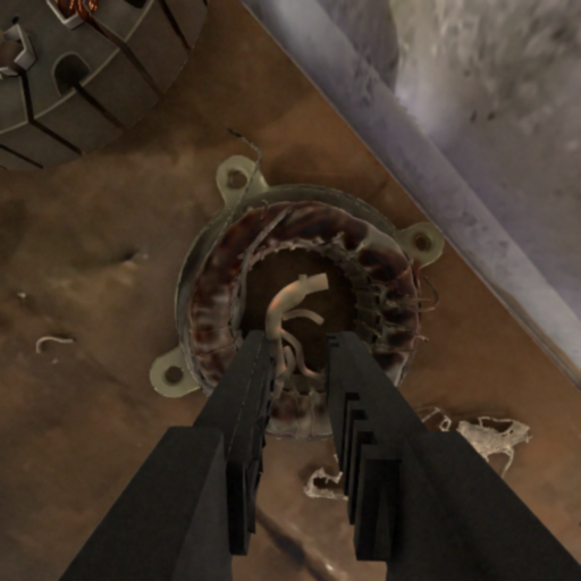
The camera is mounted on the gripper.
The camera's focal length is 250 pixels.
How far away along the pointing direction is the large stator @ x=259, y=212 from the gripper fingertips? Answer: About 22 mm
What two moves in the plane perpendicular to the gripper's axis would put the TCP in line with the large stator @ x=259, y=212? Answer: Left 13 mm, then up 39 mm
